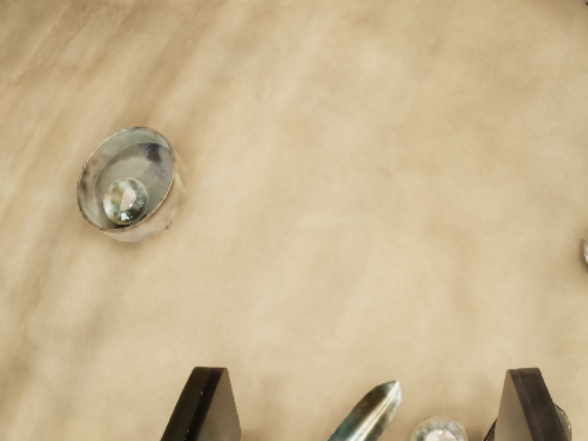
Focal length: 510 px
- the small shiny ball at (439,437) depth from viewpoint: 14 centimetres
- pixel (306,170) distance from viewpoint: 19 centimetres
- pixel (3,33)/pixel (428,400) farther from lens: Pixel (3,33)
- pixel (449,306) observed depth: 16 centimetres
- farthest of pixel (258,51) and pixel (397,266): Pixel (258,51)
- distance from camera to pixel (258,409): 17 centimetres
